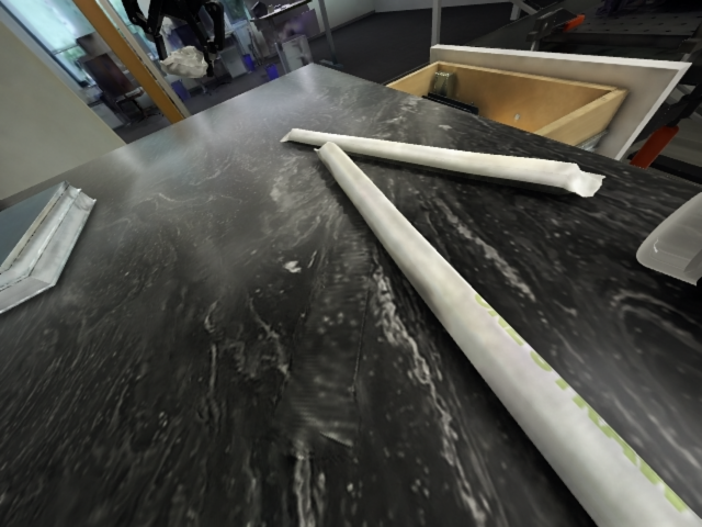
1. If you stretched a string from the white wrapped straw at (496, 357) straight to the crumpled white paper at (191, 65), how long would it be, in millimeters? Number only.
583
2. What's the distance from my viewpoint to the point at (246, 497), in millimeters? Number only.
72
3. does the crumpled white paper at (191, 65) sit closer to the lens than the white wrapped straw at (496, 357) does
No.
